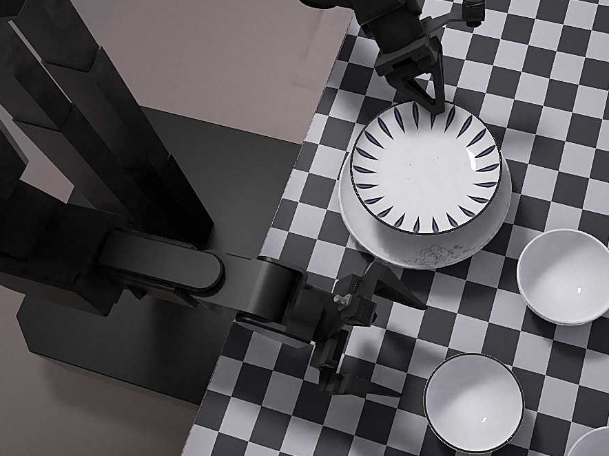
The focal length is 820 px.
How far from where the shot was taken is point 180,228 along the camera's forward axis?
5.633 feet

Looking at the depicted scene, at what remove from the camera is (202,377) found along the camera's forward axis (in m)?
1.667

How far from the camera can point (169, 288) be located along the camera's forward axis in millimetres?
884

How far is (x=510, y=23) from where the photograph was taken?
3.760ft

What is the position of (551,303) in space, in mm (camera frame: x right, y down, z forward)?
(299, 92, 989)

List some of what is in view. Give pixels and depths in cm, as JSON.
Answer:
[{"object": "white bowl", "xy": [555, 283], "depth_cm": 99.9}, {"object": "small white plate", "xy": [401, 146], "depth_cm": 100.2}]

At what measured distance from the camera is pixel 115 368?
66.73 inches

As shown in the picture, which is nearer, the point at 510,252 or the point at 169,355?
the point at 510,252

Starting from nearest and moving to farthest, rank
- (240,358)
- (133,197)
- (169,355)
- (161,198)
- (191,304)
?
1. (191,304)
2. (240,358)
3. (133,197)
4. (161,198)
5. (169,355)

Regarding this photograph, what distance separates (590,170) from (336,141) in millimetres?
335

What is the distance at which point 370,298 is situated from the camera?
87.9cm

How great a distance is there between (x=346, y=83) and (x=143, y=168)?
0.458 meters

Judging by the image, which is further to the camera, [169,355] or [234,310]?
[169,355]

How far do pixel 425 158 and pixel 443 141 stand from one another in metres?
0.032

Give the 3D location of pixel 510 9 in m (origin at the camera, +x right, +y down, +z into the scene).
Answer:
(0.293, -0.310, 1.154)

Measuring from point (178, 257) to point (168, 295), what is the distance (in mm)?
51

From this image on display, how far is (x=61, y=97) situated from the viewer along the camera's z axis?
1.079 meters

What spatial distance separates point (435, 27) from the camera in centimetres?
92.8
